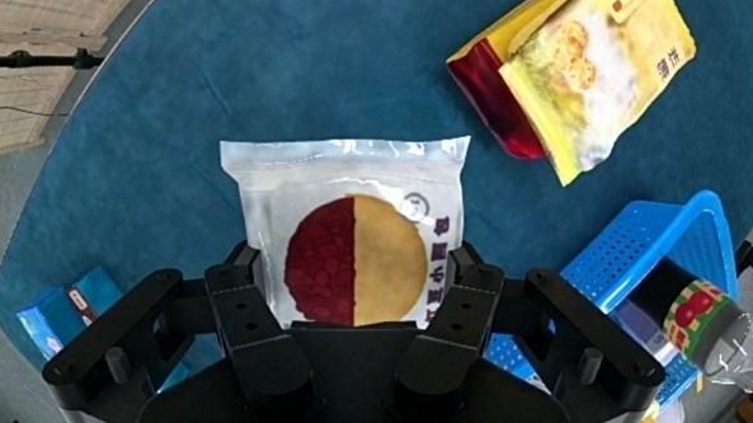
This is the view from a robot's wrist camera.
Expressed in the hand's own frame, the displacement to the yellow snack bag at (607, 45) is 147 millimetres right, 102 millimetres up and 41 millimetres forward.
